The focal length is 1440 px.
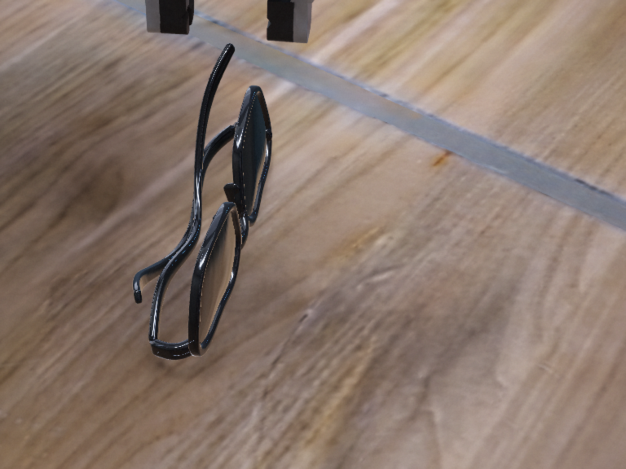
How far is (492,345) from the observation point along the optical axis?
538mm

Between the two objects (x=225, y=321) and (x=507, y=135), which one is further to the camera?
(x=507, y=135)

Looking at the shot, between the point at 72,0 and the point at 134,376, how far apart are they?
0.25 meters

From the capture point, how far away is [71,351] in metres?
0.52

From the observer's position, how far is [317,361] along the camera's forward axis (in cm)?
52.6

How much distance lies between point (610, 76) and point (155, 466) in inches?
12.24

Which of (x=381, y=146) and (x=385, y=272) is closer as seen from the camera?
(x=385, y=272)

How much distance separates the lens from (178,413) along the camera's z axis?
50.4cm

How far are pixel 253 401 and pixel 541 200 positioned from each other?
0.17m

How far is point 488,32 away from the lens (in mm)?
697

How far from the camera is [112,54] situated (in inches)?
26.19

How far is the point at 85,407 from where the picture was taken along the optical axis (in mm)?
503

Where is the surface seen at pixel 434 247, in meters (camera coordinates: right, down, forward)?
(0.048, 0.005, 0.577)

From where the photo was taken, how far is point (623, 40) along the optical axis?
699 millimetres

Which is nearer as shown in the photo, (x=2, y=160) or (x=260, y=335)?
(x=260, y=335)

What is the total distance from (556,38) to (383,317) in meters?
0.22

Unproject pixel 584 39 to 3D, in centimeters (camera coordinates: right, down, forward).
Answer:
(13.2, -9.4, 69.8)
